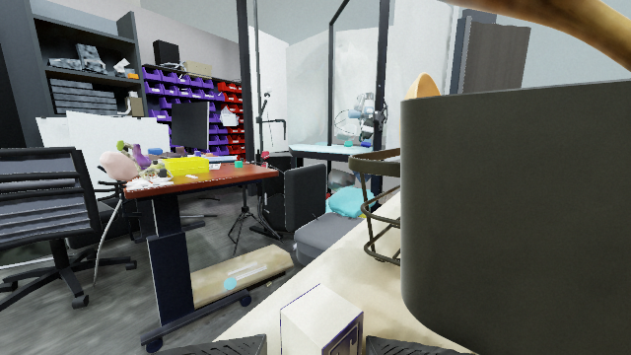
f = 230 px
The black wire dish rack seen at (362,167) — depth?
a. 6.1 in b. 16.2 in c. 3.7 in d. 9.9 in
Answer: a. 6.1 in
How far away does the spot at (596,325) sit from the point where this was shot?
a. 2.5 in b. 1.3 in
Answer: a. 2.5 in
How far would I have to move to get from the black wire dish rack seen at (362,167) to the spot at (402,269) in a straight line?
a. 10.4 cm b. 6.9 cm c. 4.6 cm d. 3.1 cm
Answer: b. 6.9 cm
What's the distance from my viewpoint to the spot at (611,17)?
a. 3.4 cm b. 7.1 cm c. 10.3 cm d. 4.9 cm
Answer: b. 7.1 cm
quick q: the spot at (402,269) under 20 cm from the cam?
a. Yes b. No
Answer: a. Yes
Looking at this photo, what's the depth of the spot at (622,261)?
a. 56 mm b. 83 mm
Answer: a. 56 mm
